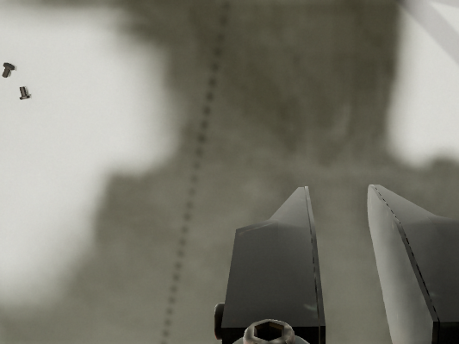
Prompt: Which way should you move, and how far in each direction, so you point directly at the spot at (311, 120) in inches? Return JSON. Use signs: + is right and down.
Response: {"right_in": -0.2, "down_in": -0.5}

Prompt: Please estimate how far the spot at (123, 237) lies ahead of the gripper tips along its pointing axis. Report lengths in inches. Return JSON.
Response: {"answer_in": 0.6}

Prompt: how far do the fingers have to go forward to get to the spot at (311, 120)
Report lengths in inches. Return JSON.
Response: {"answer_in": 0.6}

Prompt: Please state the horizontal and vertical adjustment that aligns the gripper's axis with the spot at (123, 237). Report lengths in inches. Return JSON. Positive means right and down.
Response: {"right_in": -1.9, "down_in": 0.7}

